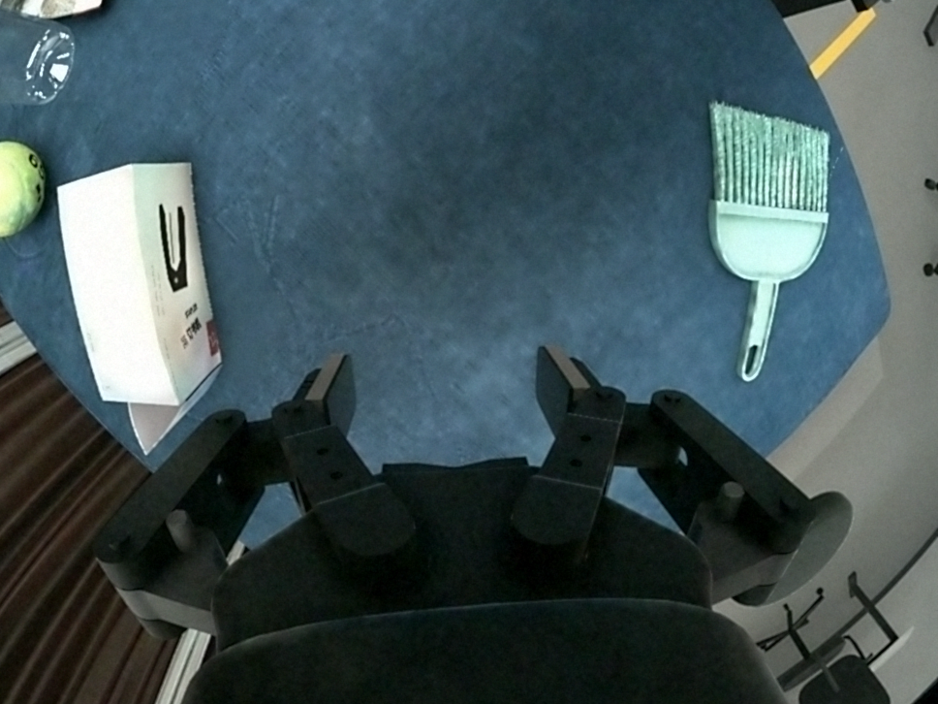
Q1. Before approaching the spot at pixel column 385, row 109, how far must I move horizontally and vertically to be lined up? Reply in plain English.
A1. 0.029 metres left and 0.109 metres up.

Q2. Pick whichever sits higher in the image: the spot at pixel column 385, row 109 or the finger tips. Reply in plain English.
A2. The spot at pixel column 385, row 109 is higher in the image.

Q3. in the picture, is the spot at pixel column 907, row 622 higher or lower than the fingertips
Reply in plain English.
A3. In the picture, the spot at pixel column 907, row 622 appears lower than the fingertips.

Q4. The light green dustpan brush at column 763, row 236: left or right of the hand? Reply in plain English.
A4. Right for the light green dustpan brush at column 763, row 236.

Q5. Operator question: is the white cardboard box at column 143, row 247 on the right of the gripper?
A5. no

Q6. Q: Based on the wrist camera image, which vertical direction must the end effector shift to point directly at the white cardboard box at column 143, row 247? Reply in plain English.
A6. Up, toward the white cardboard box at column 143, row 247.

